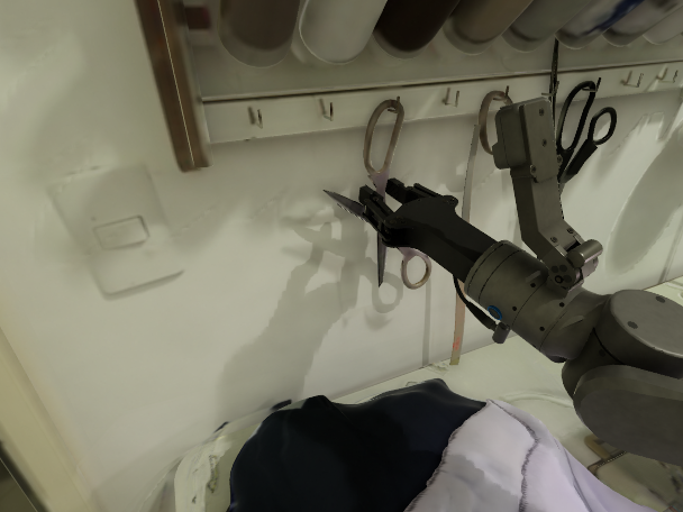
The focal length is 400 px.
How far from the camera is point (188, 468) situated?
19.21 inches

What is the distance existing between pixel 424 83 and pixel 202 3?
21.1 centimetres

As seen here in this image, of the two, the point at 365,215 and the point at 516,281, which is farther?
the point at 365,215

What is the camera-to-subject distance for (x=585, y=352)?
0.885 feet

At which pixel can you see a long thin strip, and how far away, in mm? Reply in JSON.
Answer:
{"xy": [481, 120], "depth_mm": 439}

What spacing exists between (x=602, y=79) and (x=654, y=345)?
39.3 centimetres

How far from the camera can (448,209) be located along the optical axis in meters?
0.384

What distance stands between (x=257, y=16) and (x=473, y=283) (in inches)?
9.59

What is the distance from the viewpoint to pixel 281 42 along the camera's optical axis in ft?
0.932

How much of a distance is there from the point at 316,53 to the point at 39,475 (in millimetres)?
519

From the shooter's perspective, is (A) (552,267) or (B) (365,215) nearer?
(A) (552,267)

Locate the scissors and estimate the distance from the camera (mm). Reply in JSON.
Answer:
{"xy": [374, 175], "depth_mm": 417}

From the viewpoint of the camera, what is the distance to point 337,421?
1.484ft

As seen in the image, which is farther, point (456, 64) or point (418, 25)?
point (456, 64)

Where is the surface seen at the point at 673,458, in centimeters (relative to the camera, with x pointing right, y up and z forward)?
(18.9, -11.5, 22.6)

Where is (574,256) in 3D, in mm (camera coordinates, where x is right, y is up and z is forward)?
(154, 0, 264)

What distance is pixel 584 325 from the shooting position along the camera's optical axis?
268 millimetres

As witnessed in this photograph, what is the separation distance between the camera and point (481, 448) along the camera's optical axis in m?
0.402

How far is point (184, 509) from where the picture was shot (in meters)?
0.445
